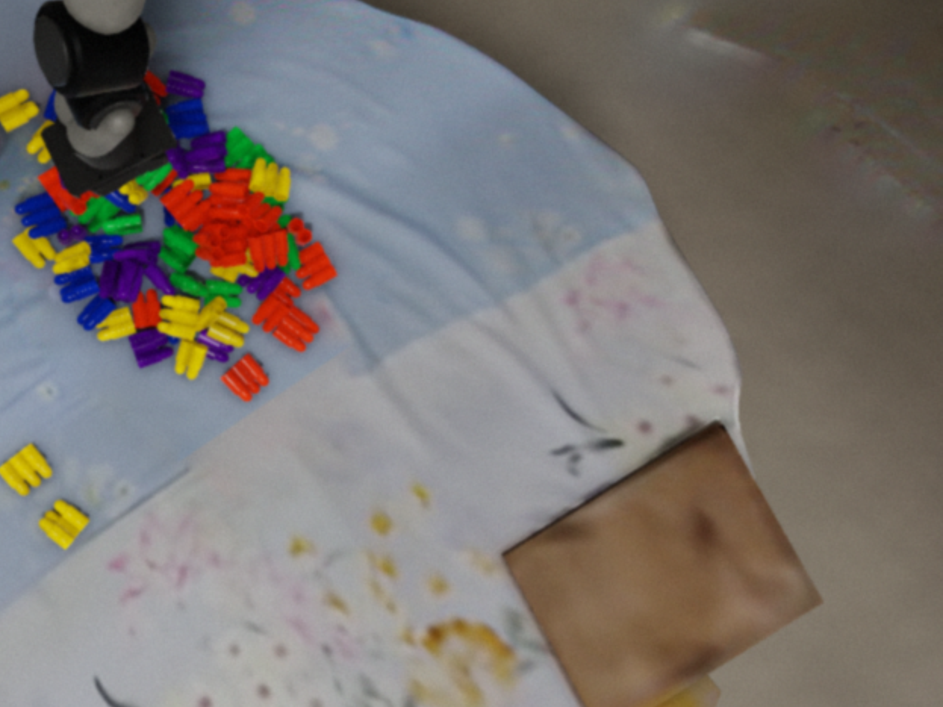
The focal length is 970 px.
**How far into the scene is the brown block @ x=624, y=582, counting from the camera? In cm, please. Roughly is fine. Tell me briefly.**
In this image, the depth of the brown block @ x=624, y=582 is roughly 111 centimetres.

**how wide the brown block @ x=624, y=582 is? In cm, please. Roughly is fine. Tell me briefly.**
In reality, the brown block @ x=624, y=582 is 31 centimetres wide.

